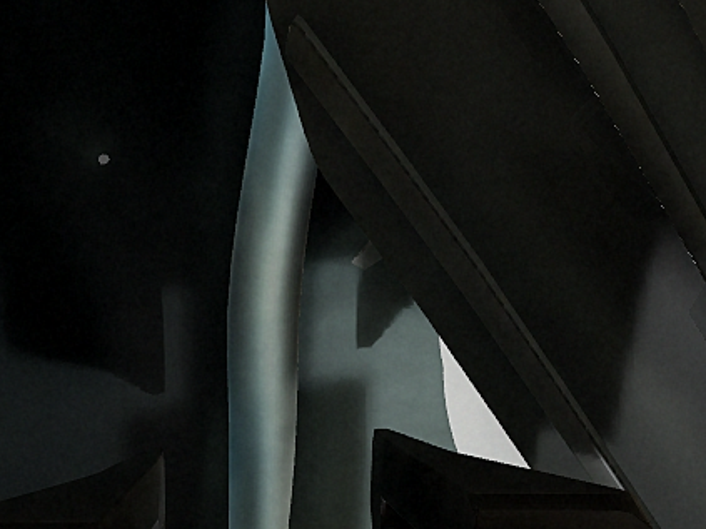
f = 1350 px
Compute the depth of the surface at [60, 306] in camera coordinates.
8.9 in

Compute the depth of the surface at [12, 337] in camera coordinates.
8.9 in

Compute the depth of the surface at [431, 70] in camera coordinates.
7.0 in

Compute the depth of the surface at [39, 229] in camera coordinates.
8.6 in

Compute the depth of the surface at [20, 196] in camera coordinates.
8.4 in

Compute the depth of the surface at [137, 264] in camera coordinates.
9.0 in

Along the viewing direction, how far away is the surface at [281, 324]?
8.6 in

